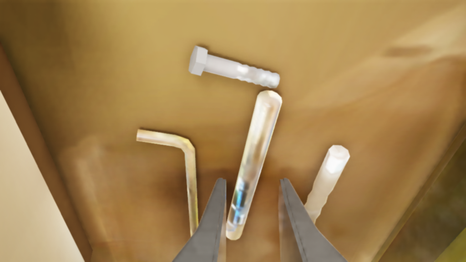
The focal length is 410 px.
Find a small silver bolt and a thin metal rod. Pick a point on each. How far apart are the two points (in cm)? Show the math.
Small silver bolt: at (236, 71), depth ≈ 10.7 cm
Thin metal rod: at (257, 152), depth ≈ 12.8 cm
Offset in the image plane ≈ 2.3 cm
Depth offset = 12.8 − 10.7 = 2.1 cm
Total distance = √(offset in the image plane² + depth offset²) = √(2.3² + 2.1²) = 3.1 cm
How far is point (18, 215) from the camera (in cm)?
10.9
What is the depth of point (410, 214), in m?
0.164
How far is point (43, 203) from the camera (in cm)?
12.5
